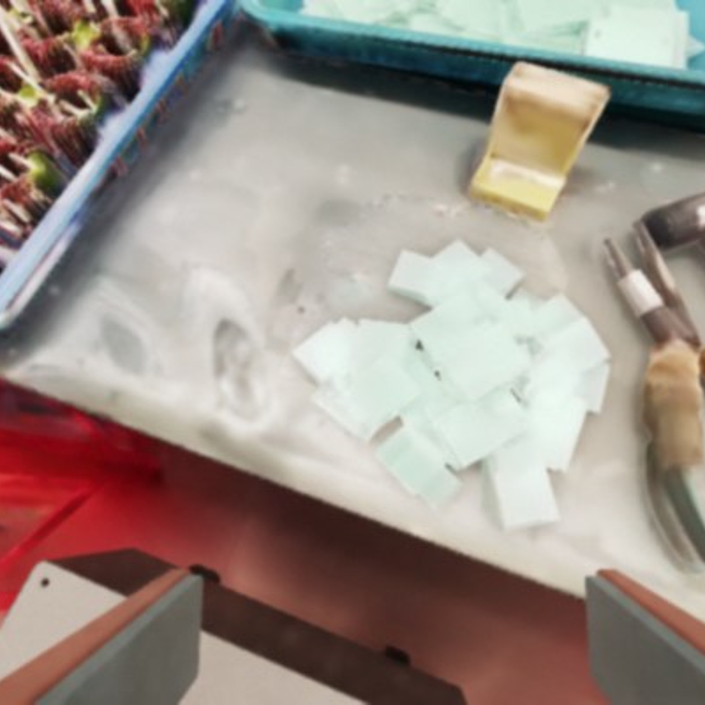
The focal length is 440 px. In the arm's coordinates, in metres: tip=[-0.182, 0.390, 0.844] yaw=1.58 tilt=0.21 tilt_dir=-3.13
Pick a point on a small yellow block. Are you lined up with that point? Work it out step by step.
Small yellow block: pixel (527, 159)
Going straight down, the gripper lands at: (386, 520)
Gap right in the image ≈ 0.080 m
Gap up in the image ≈ 0.207 m
Image right, in the arm's axes = (cos(yaw), sin(yaw)) = (cos(1.58), sin(1.58)) = (-0.009, 1.000)
Image up, in the arm's axes = (-sin(yaw), cos(yaw)) = (-1.000, -0.009)
Move = gap right · image right + gap up · image up = 0.080 · (-0.009, 1.000) + 0.207 · (-1.000, -0.009) = (-0.208, 0.078) m
Goal = tip + move = (-0.182, 0.390) + (-0.208, 0.078) = (-0.390, 0.468) m
Length of the move = √((-0.208)² + 0.078²) = 0.222 m
Lined up (within 0.02 m)? 0.222 ≥ 0.02, so no
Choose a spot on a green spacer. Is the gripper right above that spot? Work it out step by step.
Green spacer: pixel (474, 369)
Going straight down, the gripper lands at: (386, 520)
Gap right in the image ≈ 0.039 m
Gap up in the image ≈ 0.080 m
Image right, in the arm's axes = (cos(yaw), sin(yaw)) = (cos(1.58), sin(1.58)) = (-0.009, 1.000)
Image up, in the arm's axes = (-sin(yaw), cos(yaw)) = (-1.000, -0.009)
Move = gap right · image right + gap up · image up = 0.039 · (-0.009, 1.000) + 0.080 · (-1.000, -0.009) = (-0.080, 0.038) m
Goal = tip + move = (-0.182, 0.390) + (-0.080, 0.038) = (-0.262, 0.428) m
Length of the move = √((-0.080)² + 0.038²) = 0.089 m
Lined up (within 0.02 m)? 0.089 ≥ 0.02, so no
